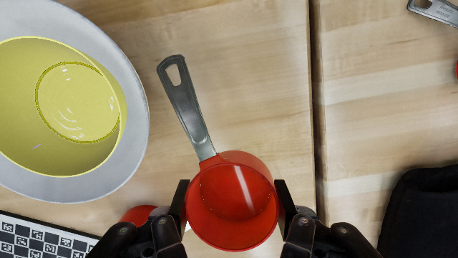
To be level with the yellow bowl at pixel (77, 113), the gripper must still advance 6.9 cm.
The lateral offset of the yellow bowl at pixel (77, 113) from the gripper fingertips is 15.8 cm to the left.
The gripper's vertical error to the yellow bowl at pixel (77, 113), expressed in its own frame, is 4.0 cm up.
